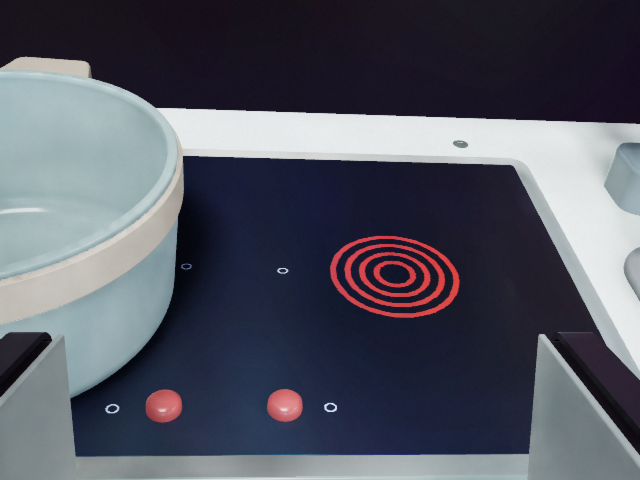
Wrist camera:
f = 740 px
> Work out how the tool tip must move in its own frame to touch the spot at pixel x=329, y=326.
You'd move 0.6 centimetres to the right, 3.8 centimetres down and 13.2 centimetres forward.
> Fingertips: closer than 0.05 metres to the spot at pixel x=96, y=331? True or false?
false
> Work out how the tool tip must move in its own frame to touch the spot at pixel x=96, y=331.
The fingertips will meet the spot at pixel x=96, y=331 after a gripper-frame move of 6.0 centimetres to the left, 2.1 centimetres down and 8.5 centimetres forward.
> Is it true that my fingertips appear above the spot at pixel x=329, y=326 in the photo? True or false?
False.
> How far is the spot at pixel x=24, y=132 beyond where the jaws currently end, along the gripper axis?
Close to 17.1 centimetres.
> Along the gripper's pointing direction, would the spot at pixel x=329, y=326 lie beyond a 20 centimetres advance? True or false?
false
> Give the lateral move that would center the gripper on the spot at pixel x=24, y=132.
Approximately 10.8 centimetres to the left.
